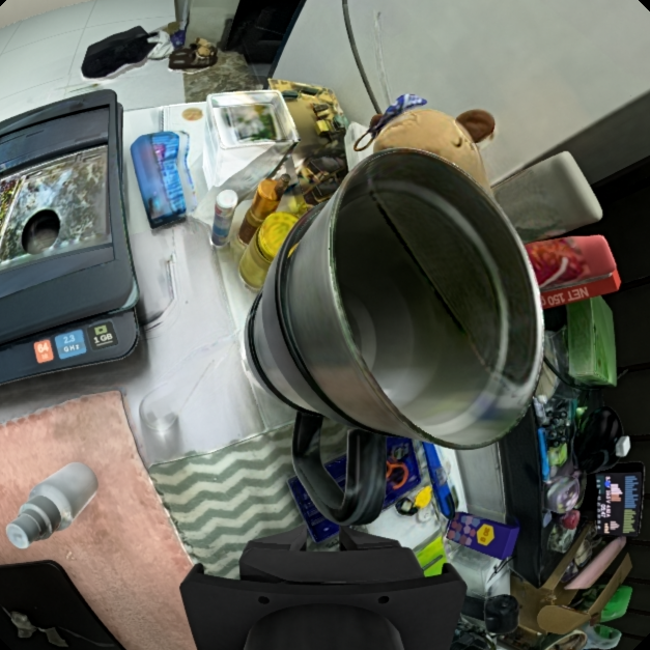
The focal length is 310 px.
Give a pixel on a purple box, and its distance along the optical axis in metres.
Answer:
(490, 542), 0.243 metres

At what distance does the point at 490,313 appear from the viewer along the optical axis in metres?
0.13

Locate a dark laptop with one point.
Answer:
(63,295)

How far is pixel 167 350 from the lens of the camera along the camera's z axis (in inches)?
8.82

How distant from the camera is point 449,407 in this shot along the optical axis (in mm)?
117

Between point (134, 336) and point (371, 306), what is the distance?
6.29 inches

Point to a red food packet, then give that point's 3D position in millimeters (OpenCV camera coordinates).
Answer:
(552, 254), at (129, -40, 141)

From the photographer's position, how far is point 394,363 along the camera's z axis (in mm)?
186

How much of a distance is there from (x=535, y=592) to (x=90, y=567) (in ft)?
1.58

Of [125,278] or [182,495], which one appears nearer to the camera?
[125,278]

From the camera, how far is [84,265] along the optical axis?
0.17 metres

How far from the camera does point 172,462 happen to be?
0.20 m

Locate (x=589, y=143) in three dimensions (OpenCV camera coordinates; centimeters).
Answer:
(20.0, -13.6, 14.6)

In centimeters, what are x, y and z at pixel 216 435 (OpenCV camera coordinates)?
(-8.6, 8.8, 22.7)

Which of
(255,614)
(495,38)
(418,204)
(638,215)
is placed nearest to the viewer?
(255,614)

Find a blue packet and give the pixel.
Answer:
(163, 173)

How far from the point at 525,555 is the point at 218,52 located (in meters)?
2.15

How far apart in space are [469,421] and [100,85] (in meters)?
1.78

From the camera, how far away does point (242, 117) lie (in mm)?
207

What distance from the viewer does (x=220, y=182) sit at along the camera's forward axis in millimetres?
225

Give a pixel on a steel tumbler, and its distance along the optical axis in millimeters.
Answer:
(459, 306), 146 millimeters

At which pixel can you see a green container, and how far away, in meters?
[592,360], 0.197 meters

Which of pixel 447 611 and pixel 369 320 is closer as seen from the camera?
pixel 447 611
